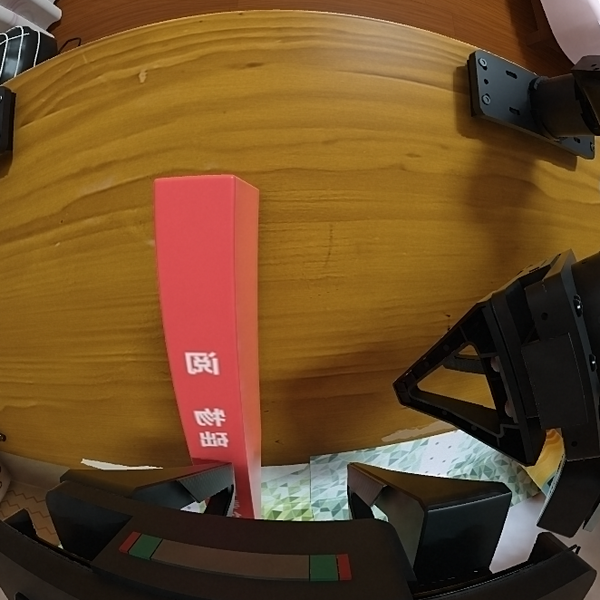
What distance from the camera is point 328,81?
0.203m

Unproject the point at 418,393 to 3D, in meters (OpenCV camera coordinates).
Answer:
(0.060, 0.047, 0.141)

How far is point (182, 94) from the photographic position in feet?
0.636

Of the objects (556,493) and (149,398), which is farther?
(149,398)

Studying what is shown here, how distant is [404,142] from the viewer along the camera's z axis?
0.226 meters

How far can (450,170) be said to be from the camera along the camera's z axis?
0.238m

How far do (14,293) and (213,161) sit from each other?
25.3 cm

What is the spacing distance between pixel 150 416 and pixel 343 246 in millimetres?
264

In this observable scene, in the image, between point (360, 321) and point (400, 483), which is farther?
point (360, 321)

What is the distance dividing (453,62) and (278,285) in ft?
0.894

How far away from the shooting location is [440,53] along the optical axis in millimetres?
198

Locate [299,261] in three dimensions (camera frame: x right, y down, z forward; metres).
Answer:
(0.000, -0.032, 0.252)

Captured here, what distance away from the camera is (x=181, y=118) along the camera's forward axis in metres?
0.201

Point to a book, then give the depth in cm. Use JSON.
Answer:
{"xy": [226, 364], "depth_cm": 9.8}

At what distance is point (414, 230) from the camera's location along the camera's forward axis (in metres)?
0.254

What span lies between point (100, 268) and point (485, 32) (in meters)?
1.530

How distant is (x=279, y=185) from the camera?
0.229 metres

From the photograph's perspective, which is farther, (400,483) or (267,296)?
(267,296)
